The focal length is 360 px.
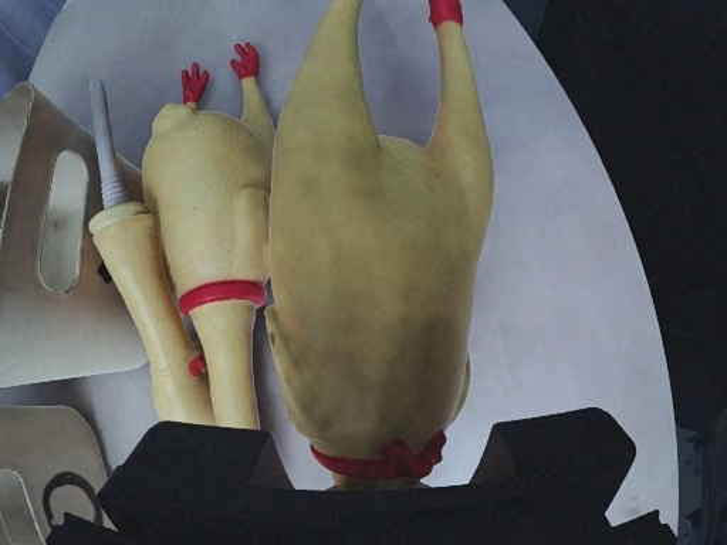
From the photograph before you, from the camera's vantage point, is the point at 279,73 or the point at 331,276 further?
the point at 279,73

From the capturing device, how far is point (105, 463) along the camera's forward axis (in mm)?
230

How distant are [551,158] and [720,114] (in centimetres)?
22.5

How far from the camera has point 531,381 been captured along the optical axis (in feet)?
0.626

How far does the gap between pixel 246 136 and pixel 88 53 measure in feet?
1.405

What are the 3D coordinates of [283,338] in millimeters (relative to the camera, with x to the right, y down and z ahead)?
(-25, 21, 111)

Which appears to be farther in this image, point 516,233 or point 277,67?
point 277,67

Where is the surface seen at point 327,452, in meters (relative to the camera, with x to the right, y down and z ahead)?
(-0.012, 0.058, 0.107)

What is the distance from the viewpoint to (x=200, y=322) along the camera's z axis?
178 millimetres

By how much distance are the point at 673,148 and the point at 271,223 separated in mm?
471

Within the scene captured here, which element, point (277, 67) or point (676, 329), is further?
point (676, 329)

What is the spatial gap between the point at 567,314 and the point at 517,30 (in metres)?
0.227

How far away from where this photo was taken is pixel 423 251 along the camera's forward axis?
4.18 inches

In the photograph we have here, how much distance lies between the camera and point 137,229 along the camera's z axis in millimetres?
160

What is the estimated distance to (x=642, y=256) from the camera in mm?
441

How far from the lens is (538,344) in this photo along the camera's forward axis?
0.636ft

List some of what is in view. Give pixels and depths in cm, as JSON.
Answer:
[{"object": "yellow rubber chicken", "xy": [396, 266], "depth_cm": 10.3}]

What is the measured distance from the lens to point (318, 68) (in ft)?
0.335
